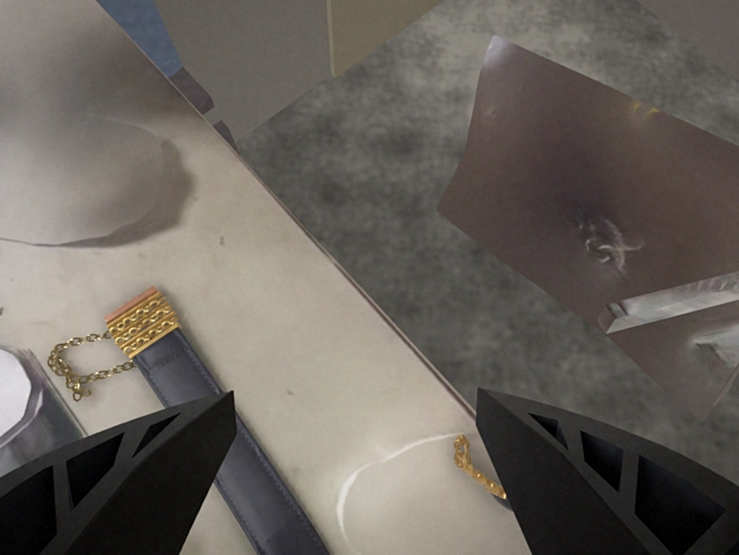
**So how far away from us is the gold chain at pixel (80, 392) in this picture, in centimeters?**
30.2 centimetres

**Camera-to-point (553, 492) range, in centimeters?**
8.1 centimetres

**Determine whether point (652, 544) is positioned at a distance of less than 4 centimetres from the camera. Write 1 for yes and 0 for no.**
0

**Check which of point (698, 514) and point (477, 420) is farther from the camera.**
point (477, 420)

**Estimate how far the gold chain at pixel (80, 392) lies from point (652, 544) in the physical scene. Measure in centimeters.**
32.4 centimetres

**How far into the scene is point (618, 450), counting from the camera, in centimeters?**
8.1 centimetres

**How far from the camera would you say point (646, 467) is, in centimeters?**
7.8 centimetres

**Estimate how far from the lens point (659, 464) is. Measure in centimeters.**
7.6 centimetres

